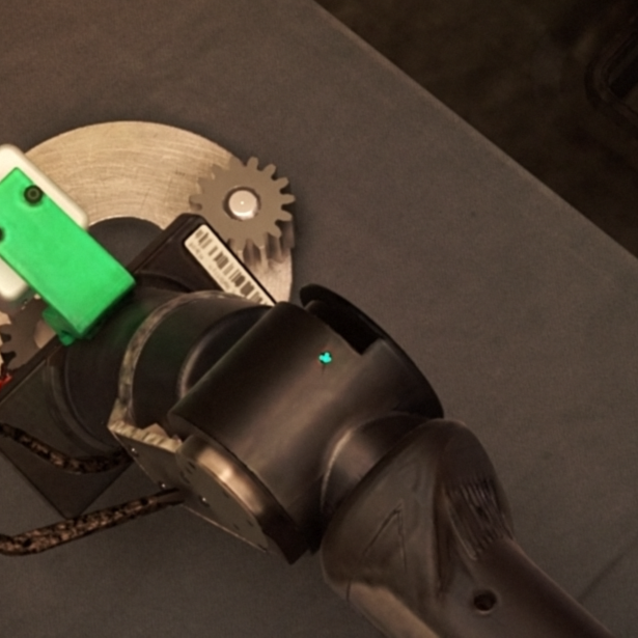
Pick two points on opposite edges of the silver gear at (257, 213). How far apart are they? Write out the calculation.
Real size ≈ 4.7 cm
Opposite edges: (210, 167), (293, 247)
Size in the image = √((293 - 210)² + (247 - 167)²) = 115 px
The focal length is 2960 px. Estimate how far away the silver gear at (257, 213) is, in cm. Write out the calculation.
Distance from the camera = focal length · real size / size in the image = 2960 · 4.7 / 115 = 121.0 cm
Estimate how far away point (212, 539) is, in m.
1.15
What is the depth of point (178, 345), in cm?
93.5
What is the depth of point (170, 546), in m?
1.15
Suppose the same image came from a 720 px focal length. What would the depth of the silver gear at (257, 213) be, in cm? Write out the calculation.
Distance from the camera = focal length · real size / size in the image = 720 · 4.7 / 115 = 29.4 cm
